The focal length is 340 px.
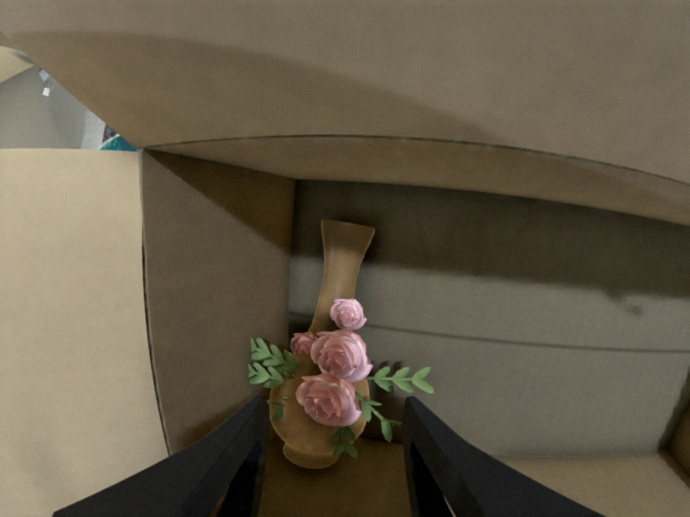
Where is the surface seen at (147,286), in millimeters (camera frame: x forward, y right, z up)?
(81, -53, -8)

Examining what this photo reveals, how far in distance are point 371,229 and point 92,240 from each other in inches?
4.24

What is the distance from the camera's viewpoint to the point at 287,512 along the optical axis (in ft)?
0.390

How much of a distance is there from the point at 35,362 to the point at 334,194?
0.142 meters

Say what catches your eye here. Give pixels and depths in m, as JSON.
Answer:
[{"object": "pink flower vase", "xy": [302, 400], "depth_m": 0.131}]

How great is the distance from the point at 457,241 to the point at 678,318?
14.2 cm

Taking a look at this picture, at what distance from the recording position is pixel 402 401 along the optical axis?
0.170 m

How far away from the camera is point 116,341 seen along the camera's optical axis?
0.075 m

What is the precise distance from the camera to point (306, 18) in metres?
0.035

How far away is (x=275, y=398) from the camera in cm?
14.4

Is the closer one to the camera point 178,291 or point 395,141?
point 395,141

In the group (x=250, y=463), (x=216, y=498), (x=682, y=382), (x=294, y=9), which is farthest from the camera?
(x=682, y=382)

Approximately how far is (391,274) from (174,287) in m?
0.102

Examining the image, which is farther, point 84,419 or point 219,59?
point 84,419

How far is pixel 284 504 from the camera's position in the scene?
123mm

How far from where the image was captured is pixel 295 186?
170mm

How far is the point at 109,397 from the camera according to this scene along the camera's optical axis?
7.4cm

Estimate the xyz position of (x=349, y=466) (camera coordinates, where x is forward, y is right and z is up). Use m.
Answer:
(0.154, 0.003, -0.107)
